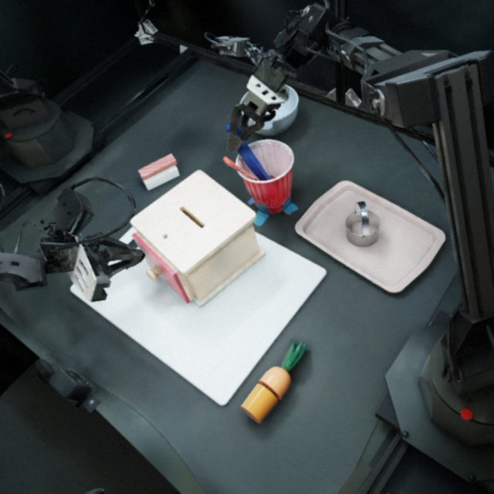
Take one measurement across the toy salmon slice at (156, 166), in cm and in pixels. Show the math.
Physical size ≈ 7.6 cm
Edges: (140, 175), (175, 158)
Apparent size = √((175 − 140)² + (175 − 158)²) = 39 px
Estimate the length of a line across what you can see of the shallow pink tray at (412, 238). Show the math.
Physical size ≈ 22.7 cm
Edges: (316, 200), (426, 268)
Apparent size = √((426 − 316)² + (268 − 200)²) = 129 px
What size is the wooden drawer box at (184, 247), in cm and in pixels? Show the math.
Physical size ≈ 19.1 cm
Edges: (149, 277), (241, 201)
Apparent size = √((241 − 149)² + (277 − 201)²) = 119 px
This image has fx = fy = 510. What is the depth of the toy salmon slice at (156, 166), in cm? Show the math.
Depth = focal length × physical size / apparent size = 510 × 7.6 / 39 = 99.4 cm
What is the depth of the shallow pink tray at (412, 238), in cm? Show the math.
Depth = focal length × physical size / apparent size = 510 × 22.7 / 129 = 89.7 cm
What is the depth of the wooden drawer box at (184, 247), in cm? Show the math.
Depth = focal length × physical size / apparent size = 510 × 19.1 / 119 = 81.9 cm
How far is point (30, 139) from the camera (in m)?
1.00
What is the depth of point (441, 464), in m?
0.62
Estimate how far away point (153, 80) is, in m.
1.19
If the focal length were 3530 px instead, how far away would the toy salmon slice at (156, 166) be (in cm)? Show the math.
Depth = focal length × physical size / apparent size = 3530 × 7.6 / 39 = 687.9 cm
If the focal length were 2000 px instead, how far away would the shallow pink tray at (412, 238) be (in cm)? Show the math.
Depth = focal length × physical size / apparent size = 2000 × 22.7 / 129 = 351.9 cm
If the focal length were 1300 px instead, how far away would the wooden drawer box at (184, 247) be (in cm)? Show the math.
Depth = focal length × physical size / apparent size = 1300 × 19.1 / 119 = 208.7 cm
